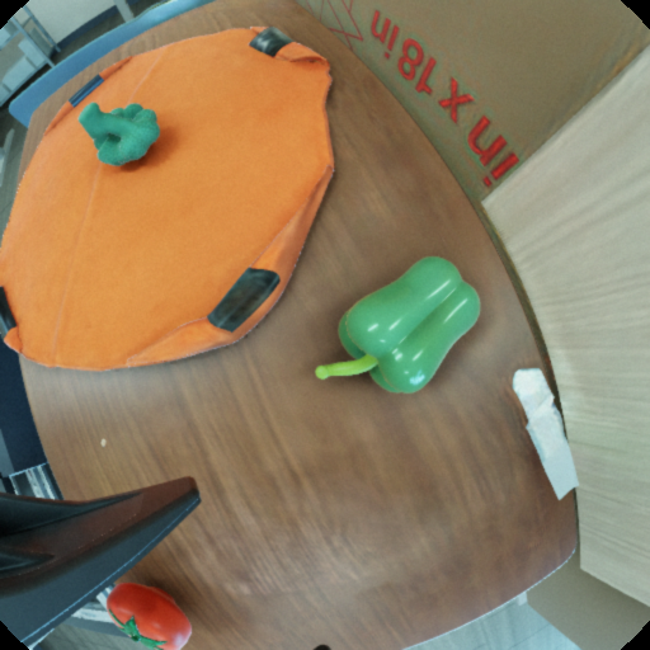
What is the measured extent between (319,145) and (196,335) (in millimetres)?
129

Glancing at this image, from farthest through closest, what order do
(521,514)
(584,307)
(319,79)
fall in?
(319,79) → (521,514) → (584,307)

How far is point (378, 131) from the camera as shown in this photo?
0.163 metres

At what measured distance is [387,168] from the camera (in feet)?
0.524

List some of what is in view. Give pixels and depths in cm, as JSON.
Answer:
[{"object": "red tomato", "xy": [135, 606], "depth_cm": 9.6}, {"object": "green bell pepper", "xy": [401, 314], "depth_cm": 10.7}, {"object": "green broccoli", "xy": [111, 130], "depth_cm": 13.1}]

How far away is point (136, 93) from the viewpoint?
0.169 metres

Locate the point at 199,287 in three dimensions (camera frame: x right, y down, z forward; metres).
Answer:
(-0.067, -0.020, 0.151)

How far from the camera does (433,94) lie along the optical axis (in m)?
0.140

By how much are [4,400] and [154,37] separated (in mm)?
407

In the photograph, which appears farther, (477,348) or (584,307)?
(477,348)

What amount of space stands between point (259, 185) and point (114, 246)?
3.95 inches

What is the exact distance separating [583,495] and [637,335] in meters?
0.129

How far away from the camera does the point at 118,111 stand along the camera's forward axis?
139 mm

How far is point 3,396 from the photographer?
165 millimetres

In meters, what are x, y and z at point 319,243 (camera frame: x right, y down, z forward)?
(-0.003, -0.043, 0.155)

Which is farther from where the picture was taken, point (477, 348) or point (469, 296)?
point (477, 348)

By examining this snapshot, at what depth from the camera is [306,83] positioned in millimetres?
166

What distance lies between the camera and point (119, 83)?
0.175 meters
